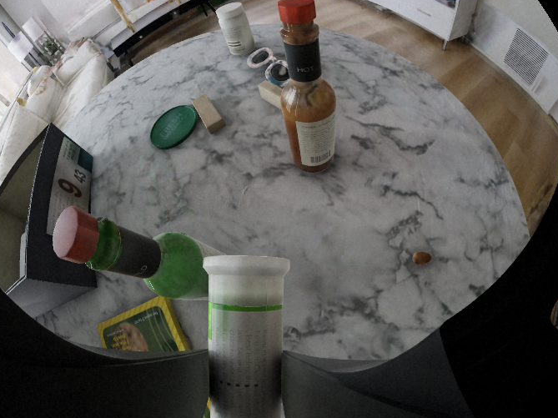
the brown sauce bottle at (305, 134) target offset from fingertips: right 4.6 cm, up 10.2 cm, forward 12.9 cm
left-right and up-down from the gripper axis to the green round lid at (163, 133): left 14.2 cm, up 12.5 cm
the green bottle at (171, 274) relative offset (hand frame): left 4.8 cm, up 1.1 cm, forward 5.3 cm
